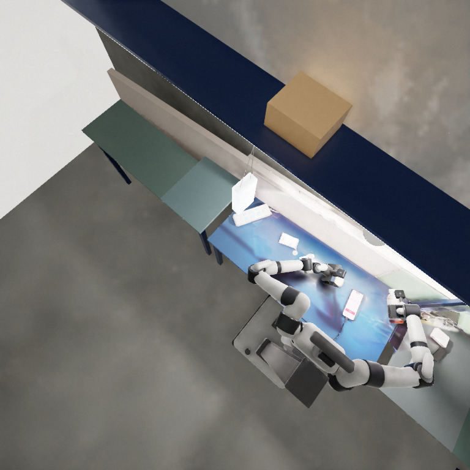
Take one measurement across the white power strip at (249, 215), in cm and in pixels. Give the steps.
True size: about 24.1 cm
Opposite edges: (234, 220), (271, 208)
Apparent size = sqrt((271 - 234)^2 + (220 - 208)^2) = 39 px
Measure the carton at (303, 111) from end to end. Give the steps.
True size: about 26.3 cm
Opposite edges: (277, 92), (334, 133)
Apparent size = sqrt((334 - 277)^2 + (133 - 92)^2) = 70 px
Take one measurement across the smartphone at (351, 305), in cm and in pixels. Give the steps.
True size: about 16.1 cm
Opposite edges: (347, 318), (358, 291)
Apparent size = sqrt((358 - 347)^2 + (318 - 291)^2) = 29 px
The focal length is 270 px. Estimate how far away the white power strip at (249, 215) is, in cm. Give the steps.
Depth = focal length * true size / apparent size = 270 * 24.1 / 39 = 166.8 cm
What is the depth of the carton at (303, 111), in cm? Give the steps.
Depth = focal length * true size / apparent size = 270 * 26.3 / 70 = 101.4 cm
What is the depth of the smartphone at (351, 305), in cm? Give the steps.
Depth = focal length * true size / apparent size = 270 * 16.1 / 29 = 149.9 cm
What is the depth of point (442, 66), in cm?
74.7
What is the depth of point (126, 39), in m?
1.243
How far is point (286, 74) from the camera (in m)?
1.133
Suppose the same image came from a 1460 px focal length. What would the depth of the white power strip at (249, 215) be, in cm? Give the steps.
Depth = focal length * true size / apparent size = 1460 * 24.1 / 39 = 902.2 cm
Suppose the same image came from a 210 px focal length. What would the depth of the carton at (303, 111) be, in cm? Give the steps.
Depth = focal length * true size / apparent size = 210 * 26.3 / 70 = 78.9 cm
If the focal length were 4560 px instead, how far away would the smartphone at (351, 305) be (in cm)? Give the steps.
Depth = focal length * true size / apparent size = 4560 * 16.1 / 29 = 2531.6 cm
